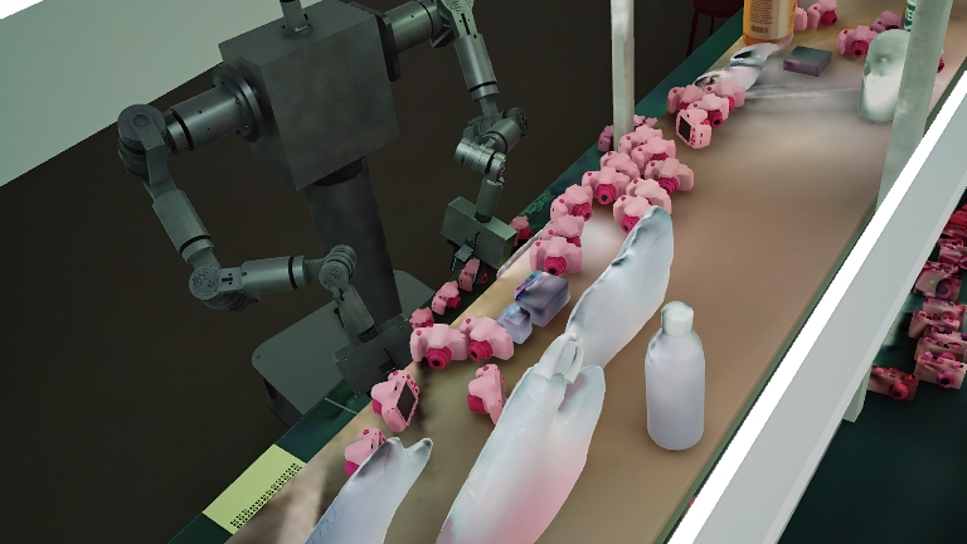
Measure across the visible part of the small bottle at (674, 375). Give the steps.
Actual size ≈ 6.6 cm
Edge pixels: (646, 375), (704, 375)
Size in pixels = 704 − 646 = 58 px
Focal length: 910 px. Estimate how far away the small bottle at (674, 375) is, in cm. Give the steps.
Distance = focal length × actual size / size in pixels = 910 × 6.6 / 58 = 103.6 cm
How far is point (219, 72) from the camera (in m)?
1.829
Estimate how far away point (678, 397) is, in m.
1.043
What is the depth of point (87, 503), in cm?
274.6
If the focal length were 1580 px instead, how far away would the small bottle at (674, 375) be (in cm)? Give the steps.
Distance = focal length × actual size / size in pixels = 1580 × 6.6 / 58 = 179.8 cm
